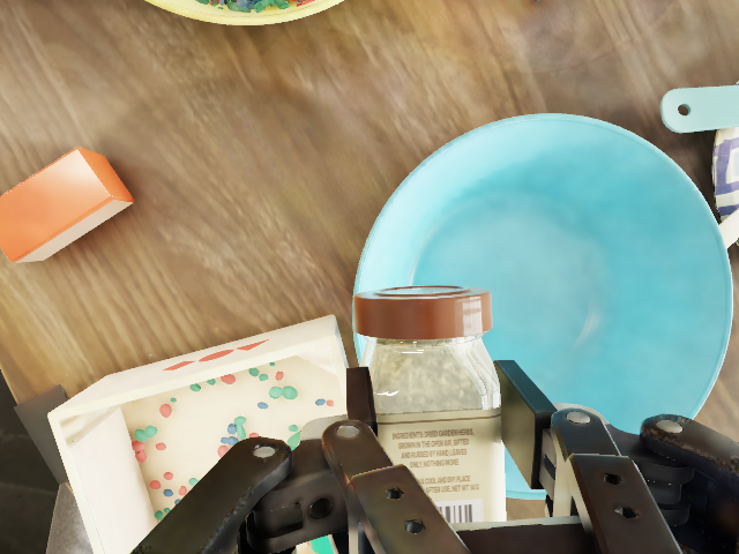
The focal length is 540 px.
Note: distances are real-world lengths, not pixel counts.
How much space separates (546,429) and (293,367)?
189 millimetres

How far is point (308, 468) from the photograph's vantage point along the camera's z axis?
4.66 inches

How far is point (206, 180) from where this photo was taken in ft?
0.96

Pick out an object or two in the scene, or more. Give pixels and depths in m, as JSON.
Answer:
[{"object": "orange-red block", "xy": [67, 202], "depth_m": 0.261}, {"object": "teal measuring scoop", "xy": [714, 113], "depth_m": 0.268}]

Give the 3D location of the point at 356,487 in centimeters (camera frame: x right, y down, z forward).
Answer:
(-0.2, 3.8, 9.6)

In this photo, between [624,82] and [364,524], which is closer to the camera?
[364,524]

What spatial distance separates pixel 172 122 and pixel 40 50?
7.6 cm

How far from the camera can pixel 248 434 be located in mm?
302

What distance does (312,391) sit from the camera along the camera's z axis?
0.992 ft

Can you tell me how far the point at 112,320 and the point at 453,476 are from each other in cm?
21.9

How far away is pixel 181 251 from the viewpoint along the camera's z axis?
0.30 metres

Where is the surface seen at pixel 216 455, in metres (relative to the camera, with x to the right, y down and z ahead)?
(-0.086, 0.100, 0.301)

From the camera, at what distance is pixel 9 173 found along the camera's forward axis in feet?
0.94

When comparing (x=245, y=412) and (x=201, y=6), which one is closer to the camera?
(x=201, y=6)

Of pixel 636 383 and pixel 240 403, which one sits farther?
pixel 240 403

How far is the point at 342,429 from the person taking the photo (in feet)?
0.40

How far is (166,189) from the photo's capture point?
0.29m

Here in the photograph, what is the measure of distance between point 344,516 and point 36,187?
0.23 metres
